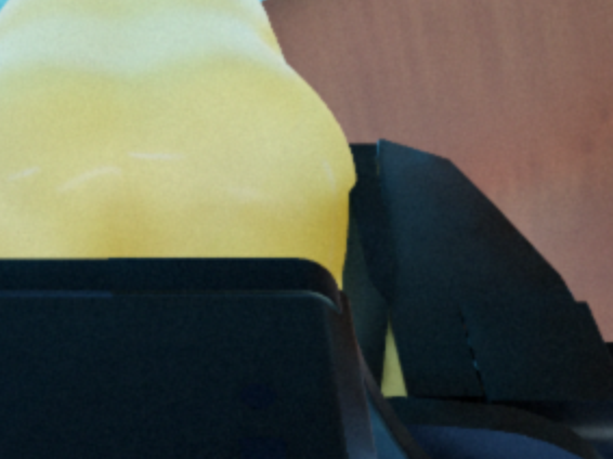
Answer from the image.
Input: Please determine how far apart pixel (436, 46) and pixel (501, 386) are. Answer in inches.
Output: about 5.1 in
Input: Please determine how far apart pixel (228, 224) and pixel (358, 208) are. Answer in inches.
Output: about 0.5 in
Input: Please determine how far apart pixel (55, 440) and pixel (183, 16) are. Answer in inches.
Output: about 3.4 in
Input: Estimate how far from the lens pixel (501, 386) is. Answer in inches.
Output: about 4.4 in
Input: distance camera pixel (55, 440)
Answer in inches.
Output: about 2.8 in
